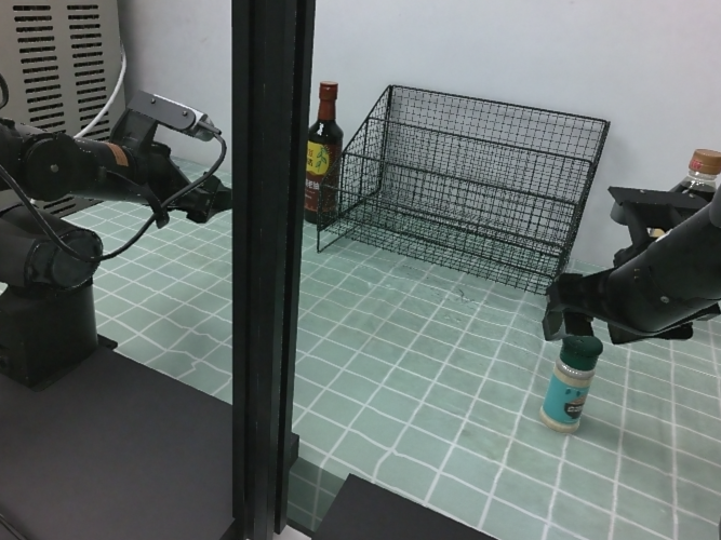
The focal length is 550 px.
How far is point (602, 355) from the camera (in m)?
0.685
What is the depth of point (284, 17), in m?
0.253
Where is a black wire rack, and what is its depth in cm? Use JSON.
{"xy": [561, 256], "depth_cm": 68.6}
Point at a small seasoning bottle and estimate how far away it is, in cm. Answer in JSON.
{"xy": [565, 383], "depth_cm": 53.7}
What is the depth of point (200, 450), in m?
0.462
